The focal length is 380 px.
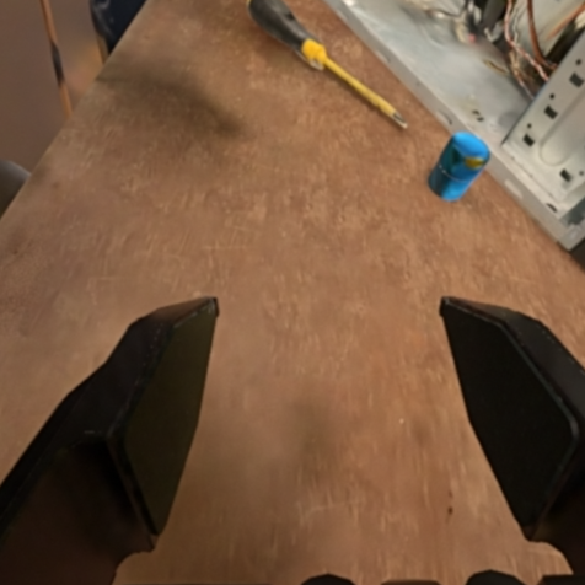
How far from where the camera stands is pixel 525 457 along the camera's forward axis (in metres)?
0.060

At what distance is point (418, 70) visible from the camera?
37.9 centimetres

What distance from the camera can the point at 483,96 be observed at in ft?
1.227

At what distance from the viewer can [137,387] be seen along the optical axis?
0.191ft

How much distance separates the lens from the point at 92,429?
0.052 m

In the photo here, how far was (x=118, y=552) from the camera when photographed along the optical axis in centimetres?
6.3

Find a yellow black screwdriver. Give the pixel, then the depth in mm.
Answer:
[277, 17], 349 mm

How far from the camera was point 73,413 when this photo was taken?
0.054 meters
